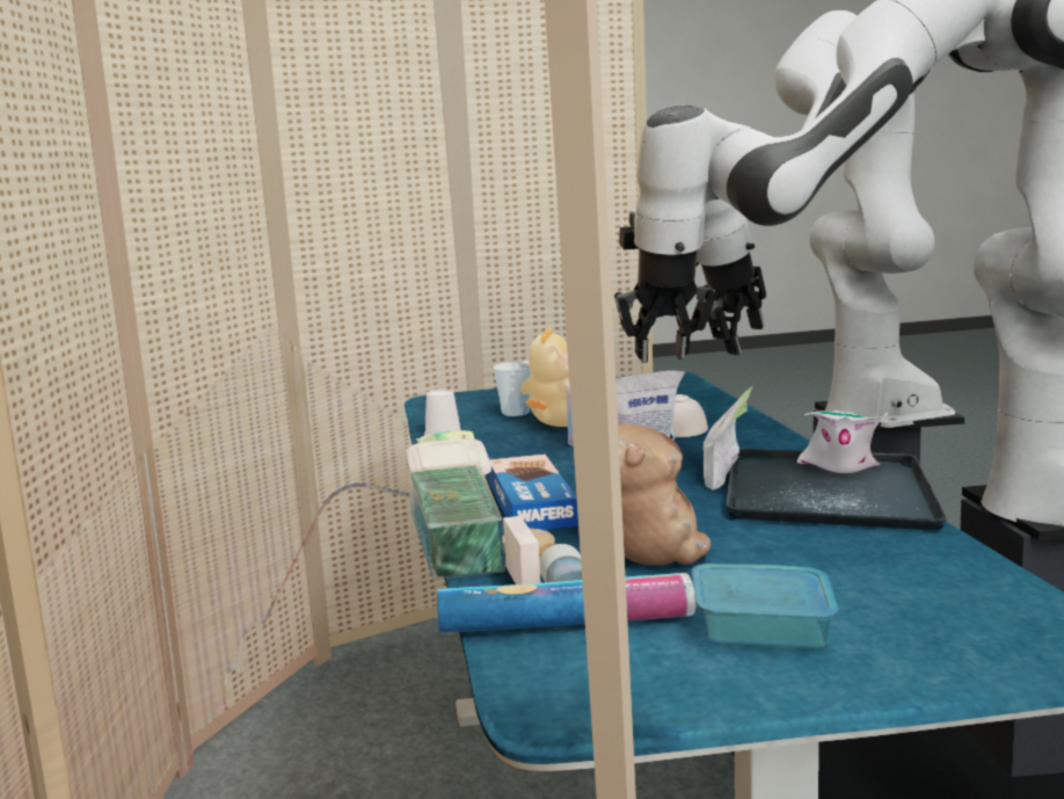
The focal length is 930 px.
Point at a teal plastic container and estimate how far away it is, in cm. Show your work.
Pixel: (793, 631)
Edges: (707, 628), (827, 635)
Span in pixels = sqrt((827 - 707)**2 + (635 - 628)**2) = 120 px
True span ~ 12.3 cm
Distance from the camera = focal length * true span / span in pixels = 930 * 12.3 / 120 = 95.3 cm
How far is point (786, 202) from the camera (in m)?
1.104
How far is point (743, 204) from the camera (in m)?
1.122
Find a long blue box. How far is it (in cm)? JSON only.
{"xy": [514, 603], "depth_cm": 107.0}
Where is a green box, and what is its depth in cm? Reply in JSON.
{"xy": [469, 518], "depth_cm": 123.4}
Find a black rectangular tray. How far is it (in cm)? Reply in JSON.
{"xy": [794, 499], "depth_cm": 140.5}
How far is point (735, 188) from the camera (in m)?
1.122
